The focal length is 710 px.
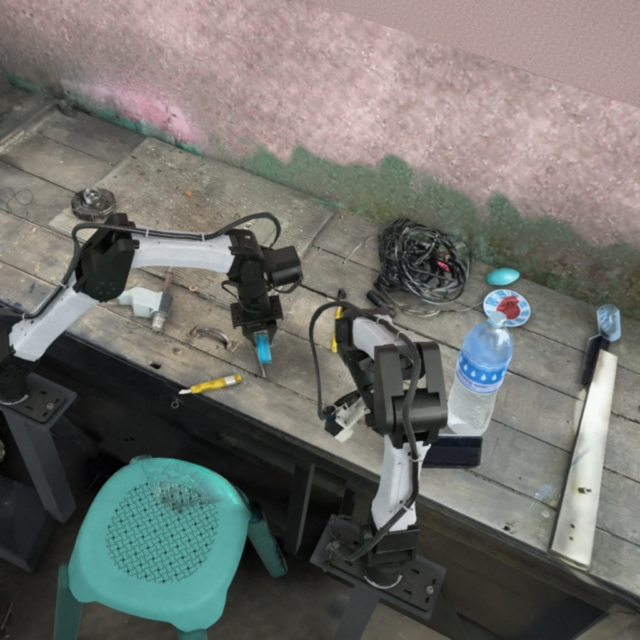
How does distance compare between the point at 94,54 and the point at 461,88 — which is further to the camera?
the point at 94,54

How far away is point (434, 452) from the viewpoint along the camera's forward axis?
1.312m

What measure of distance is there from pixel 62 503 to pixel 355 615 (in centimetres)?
79.7

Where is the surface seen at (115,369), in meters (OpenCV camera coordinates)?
(-0.439, 0.105, 1.514)

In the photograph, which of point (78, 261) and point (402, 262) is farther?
point (402, 262)

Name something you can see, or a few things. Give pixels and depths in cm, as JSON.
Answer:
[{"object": "clear water bottle", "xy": [495, 352], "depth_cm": 123.6}, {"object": "dark metal machine component", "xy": [99, 202], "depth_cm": 171.6}, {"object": "green plastic stool", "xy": [129, 557], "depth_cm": 135.3}, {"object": "light blue container", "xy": [614, 330], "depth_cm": 160.6}]

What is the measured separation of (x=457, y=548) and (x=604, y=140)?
34.29 inches

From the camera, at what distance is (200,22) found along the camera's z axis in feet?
5.358

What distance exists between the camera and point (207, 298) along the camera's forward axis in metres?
1.591

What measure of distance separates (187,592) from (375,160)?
1040 mm

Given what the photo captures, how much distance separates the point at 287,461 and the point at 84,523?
64.3 centimetres

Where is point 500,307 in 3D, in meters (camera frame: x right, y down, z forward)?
(0.424, -0.029, 1.664)

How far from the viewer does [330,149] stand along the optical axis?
1.729 metres

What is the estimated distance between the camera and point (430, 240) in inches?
68.28

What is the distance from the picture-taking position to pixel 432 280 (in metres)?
1.653

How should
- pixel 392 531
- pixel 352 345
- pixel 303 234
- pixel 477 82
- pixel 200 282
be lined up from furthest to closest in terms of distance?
pixel 303 234 → pixel 200 282 → pixel 477 82 → pixel 352 345 → pixel 392 531

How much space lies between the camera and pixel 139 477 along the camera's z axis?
1.458 meters

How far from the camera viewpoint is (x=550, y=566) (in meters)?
1.320
